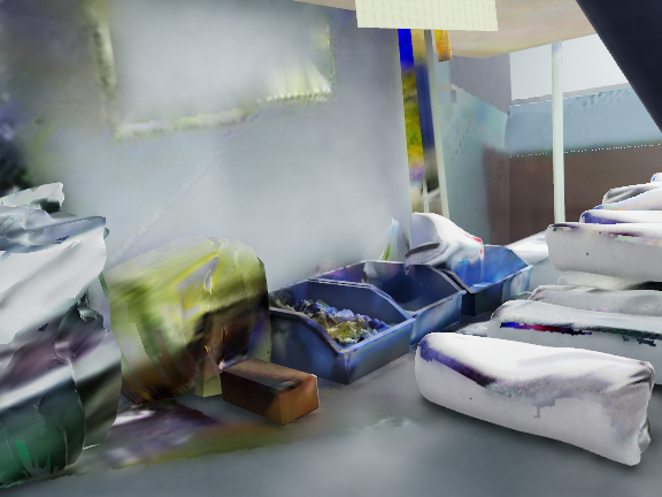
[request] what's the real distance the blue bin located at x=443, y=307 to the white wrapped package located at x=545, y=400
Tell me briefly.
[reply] Around 11.8 in.
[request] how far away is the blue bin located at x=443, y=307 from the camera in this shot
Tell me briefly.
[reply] Approximately 28.7 in.
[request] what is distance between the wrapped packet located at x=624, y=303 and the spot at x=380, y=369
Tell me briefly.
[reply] Roughly 10.4 in.
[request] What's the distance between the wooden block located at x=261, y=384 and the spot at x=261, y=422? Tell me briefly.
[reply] Estimated: 1.4 in.
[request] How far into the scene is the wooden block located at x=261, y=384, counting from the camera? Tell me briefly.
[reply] I'd say 20.7 in.
